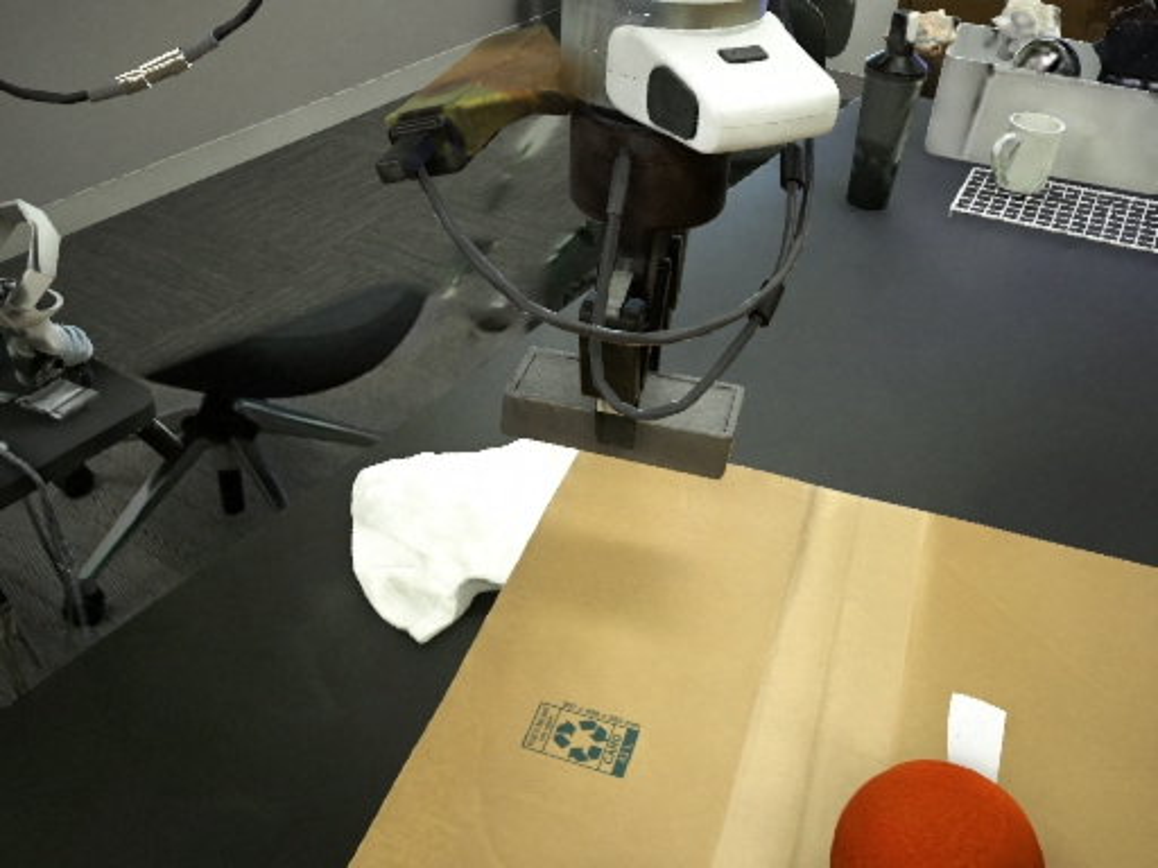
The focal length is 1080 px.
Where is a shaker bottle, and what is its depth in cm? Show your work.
Location: (874, 152)
Endpoints: (854, 206), (914, 11)
Size in the image = sqrt((914 - 854)^2 + (206 - 11)^2) = 204 px
Real size: about 28.1 cm
Distance = focal length * real size / size in the image = 1080 * 28.1 / 204 = 148.8 cm
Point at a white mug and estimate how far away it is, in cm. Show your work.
Location: (1027, 172)
Endpoints: (1011, 190), (1036, 113)
Size in the image = sqrt((1036 - 1011)^2 + (190 - 113)^2) = 81 px
Real size: about 12.7 cm
Distance = focal length * real size / size in the image = 1080 * 12.7 / 81 = 169.3 cm
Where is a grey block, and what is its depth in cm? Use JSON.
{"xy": [668, 441], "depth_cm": 56.0}
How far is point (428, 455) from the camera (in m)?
1.043
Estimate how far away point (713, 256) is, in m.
1.479
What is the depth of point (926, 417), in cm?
119.7
